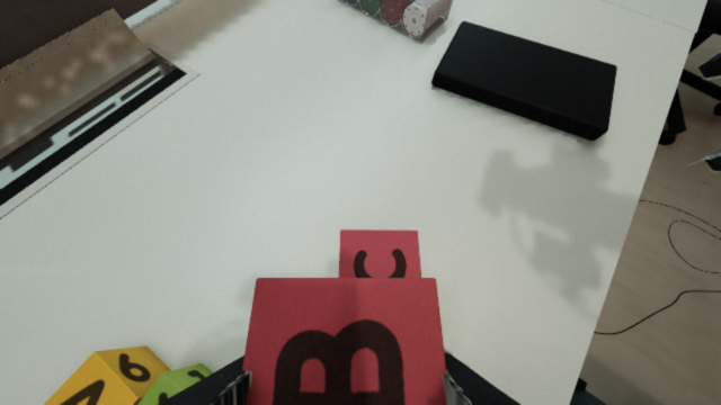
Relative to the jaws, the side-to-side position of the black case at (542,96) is 8.8 inches to the right.
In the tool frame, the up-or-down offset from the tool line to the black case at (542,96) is 6.2 inches up.
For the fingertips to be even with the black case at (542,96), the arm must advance 9.6 inches.
